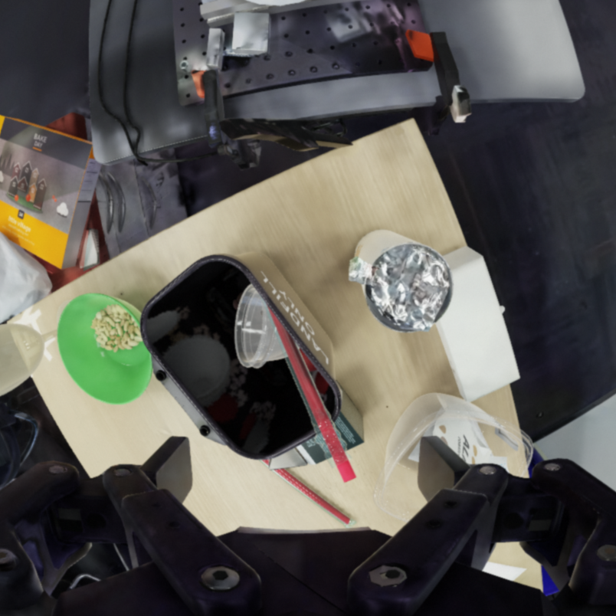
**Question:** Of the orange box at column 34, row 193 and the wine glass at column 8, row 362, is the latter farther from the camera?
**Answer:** no

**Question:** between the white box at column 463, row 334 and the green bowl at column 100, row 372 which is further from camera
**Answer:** the green bowl

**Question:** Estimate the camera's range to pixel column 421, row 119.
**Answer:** 47.5 cm

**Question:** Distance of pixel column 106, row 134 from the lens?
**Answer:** 42.5 cm

